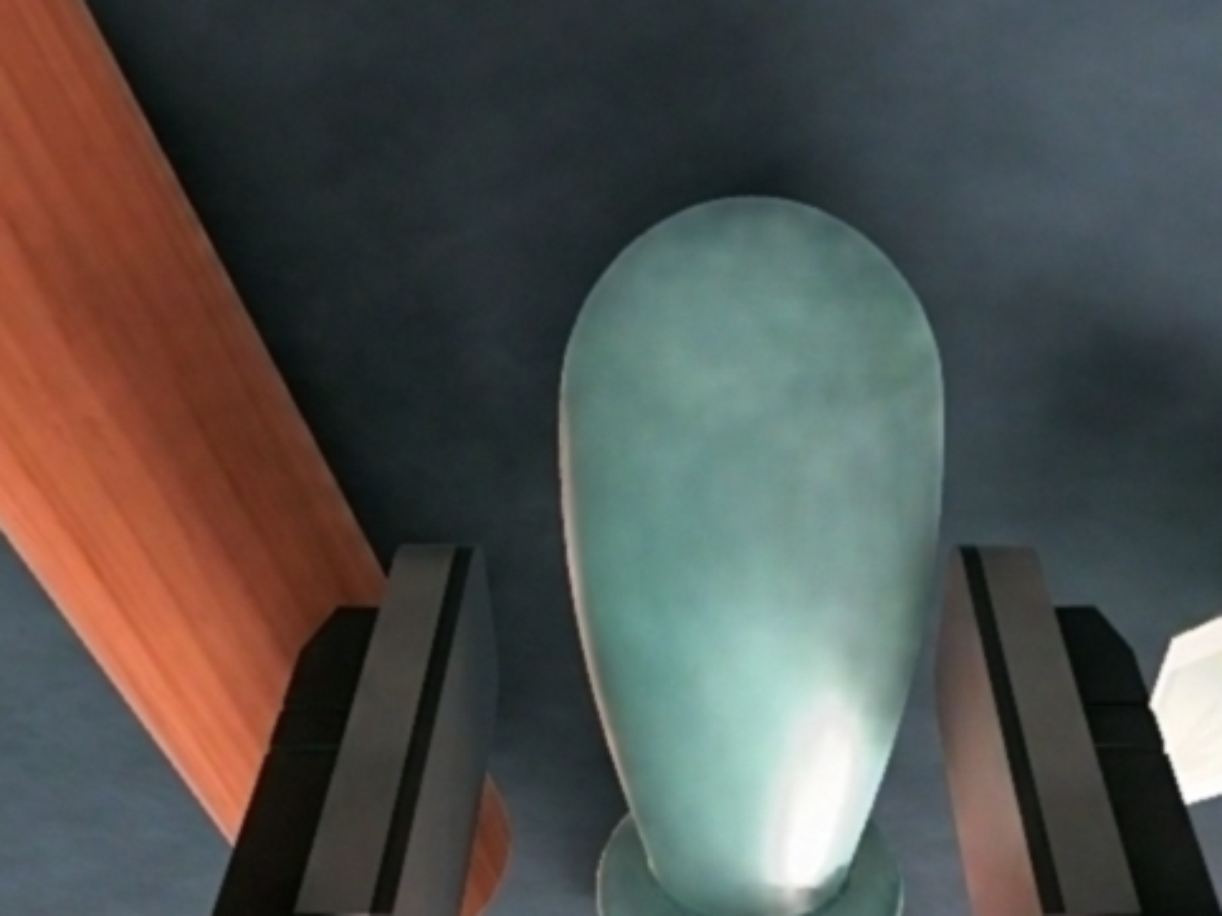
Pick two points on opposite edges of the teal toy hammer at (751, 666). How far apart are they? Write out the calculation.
True span ≈ 2.7 cm
Opposite edges: (586, 666), (915, 666)
Span in the image = 915 - 586 = 329 px
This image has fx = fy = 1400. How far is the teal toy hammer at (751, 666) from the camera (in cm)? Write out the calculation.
Depth = focal length × true span / span in the image = 1400 × 2.7 / 329 = 11.5 cm
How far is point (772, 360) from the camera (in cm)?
9.9
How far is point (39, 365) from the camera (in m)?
0.10
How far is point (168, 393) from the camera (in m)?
0.11
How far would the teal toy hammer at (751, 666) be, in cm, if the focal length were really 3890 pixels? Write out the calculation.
Depth = focal length × true span / span in the image = 3890 × 2.7 / 329 = 31.9 cm
